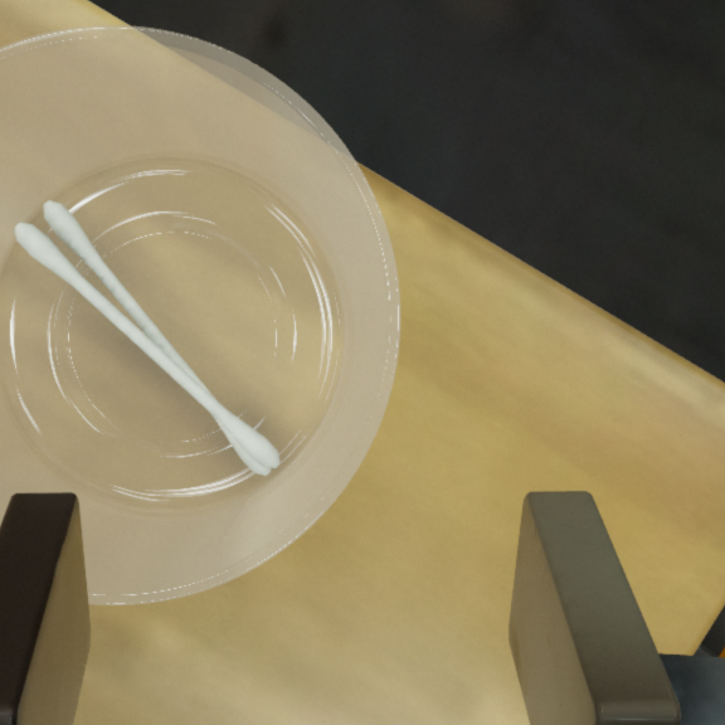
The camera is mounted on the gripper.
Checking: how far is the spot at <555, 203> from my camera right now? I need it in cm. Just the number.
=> 103.6
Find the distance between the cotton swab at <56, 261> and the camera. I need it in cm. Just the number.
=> 25.7
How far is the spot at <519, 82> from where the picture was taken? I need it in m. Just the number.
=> 1.035
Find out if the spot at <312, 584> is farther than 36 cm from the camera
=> no
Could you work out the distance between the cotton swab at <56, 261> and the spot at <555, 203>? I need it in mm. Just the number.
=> 818
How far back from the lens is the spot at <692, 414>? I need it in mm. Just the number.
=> 289
